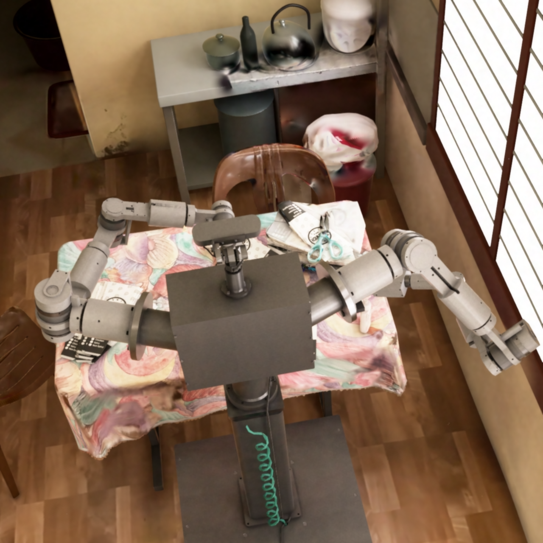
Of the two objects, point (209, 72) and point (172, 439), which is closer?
point (172, 439)

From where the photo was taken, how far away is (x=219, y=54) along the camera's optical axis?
12.718 feet

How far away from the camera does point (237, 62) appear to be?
3.954 metres

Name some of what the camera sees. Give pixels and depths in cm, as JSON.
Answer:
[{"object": "kettle", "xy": [279, 42], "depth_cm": 383.6}, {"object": "small pot", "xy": [222, 59], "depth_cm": 389.8}]

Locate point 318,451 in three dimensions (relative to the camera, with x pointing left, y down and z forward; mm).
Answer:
(-155, 591, 2944)

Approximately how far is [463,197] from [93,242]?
1.376m

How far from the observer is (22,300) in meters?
4.043

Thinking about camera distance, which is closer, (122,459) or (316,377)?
(316,377)

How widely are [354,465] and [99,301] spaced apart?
157.2cm

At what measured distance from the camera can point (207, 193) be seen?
4424 mm

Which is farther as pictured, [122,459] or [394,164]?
[394,164]

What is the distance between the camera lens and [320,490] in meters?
2.850

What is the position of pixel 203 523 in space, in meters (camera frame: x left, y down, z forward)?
(0.213, 0.787, 2.806)

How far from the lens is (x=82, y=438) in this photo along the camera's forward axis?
2.874 meters

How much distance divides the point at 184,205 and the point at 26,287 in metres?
1.913

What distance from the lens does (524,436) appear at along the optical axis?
2934 mm

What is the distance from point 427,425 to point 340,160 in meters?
1.228

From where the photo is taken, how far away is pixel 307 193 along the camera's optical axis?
4.065 m
